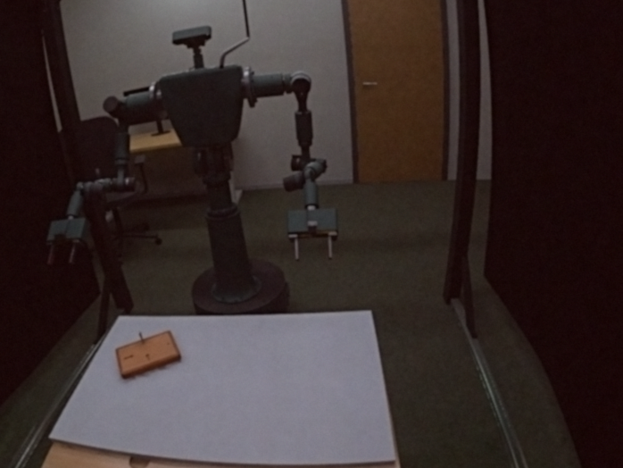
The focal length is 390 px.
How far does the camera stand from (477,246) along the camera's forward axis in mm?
2639

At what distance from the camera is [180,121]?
141.7cm

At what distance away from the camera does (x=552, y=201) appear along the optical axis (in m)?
1.27

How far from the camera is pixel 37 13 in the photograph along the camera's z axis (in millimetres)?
1393

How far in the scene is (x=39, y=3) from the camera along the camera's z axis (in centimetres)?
130.2

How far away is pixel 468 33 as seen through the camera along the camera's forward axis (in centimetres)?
145.0

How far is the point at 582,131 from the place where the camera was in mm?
1024

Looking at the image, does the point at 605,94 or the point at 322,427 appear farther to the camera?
the point at 605,94

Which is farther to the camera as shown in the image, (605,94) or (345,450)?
(605,94)

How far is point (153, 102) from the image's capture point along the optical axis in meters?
1.38

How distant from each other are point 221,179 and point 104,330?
111.6 centimetres

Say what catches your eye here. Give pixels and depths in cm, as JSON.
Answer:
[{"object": "white board", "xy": [298, 416], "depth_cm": 79.2}]

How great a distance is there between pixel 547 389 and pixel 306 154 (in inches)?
58.08

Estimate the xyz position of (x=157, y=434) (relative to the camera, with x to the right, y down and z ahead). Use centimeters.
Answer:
(-33.4, 44.5, 73.9)

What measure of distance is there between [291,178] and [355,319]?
1.636ft

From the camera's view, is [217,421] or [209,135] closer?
[217,421]

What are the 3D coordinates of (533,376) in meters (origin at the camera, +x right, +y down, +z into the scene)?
(1.041, 0.631, 1.529)

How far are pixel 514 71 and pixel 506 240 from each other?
785mm
